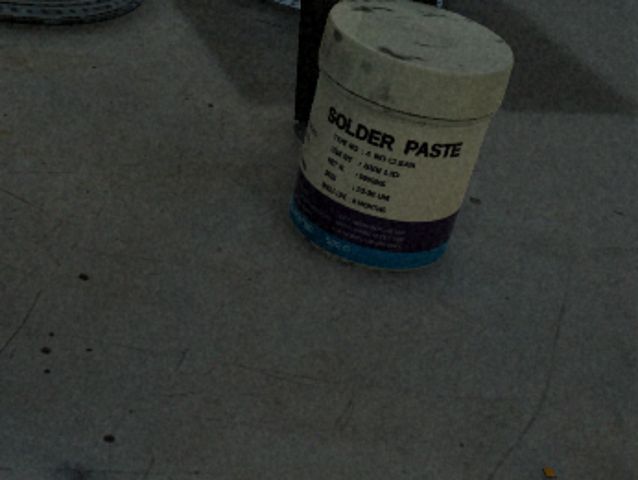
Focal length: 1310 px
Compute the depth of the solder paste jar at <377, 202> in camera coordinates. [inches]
~16.6 inches
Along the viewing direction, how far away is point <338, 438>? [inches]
~14.0 inches
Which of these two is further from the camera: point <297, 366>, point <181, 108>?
point <181, 108>
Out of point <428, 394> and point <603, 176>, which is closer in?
point <428, 394>
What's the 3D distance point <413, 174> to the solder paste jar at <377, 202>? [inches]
~0.6 inches
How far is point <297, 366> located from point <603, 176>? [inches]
~8.6 inches
